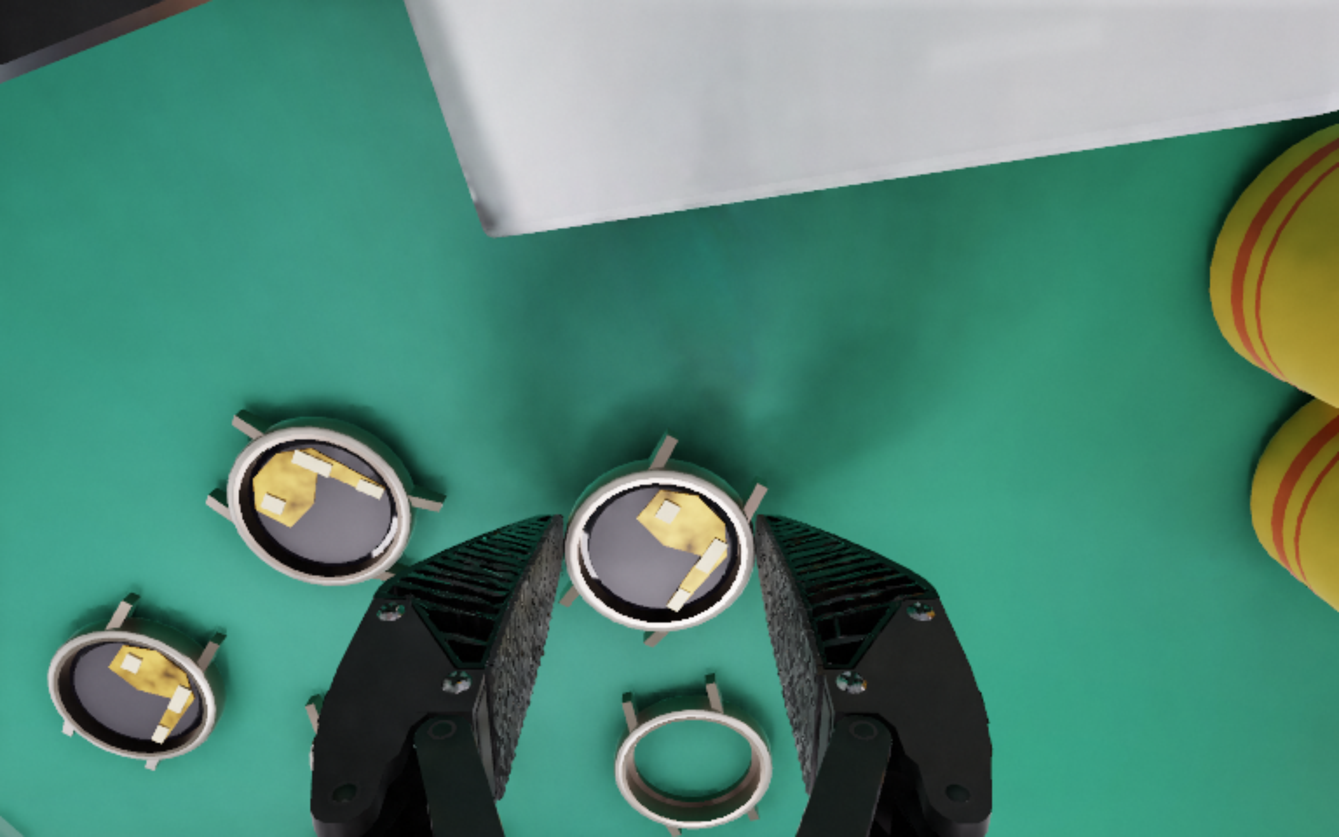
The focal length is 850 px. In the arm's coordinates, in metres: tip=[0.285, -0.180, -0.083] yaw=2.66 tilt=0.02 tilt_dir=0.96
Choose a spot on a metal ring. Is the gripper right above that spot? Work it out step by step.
Metal ring: pixel (720, 806)
Going straight down, the gripper lands at: (660, 508)
Error right in the image: about 0.016 m
Error up in the image: about -0.096 m
Image right, in the arm's axes = (cos(yaw), sin(yaw)) = (cos(2.66), sin(2.66)) = (-0.886, 0.463)
Image up, in the arm's axes = (-sin(yaw), cos(yaw)) = (-0.463, -0.886)
Move = error right * image right + error up * image up = 0.016 * (-0.886, 0.463) + (-0.096) * (-0.463, -0.886) = (0.030, 0.092) m
Target = tip + move = (0.285, -0.180) + (0.030, 0.092) = (0.315, -0.088) m
Distance to move = sqrt(0.030^2 + 0.092^2) = 0.097 m
Lined up (within 0.02 m)? 0.097 >= 0.02, so no
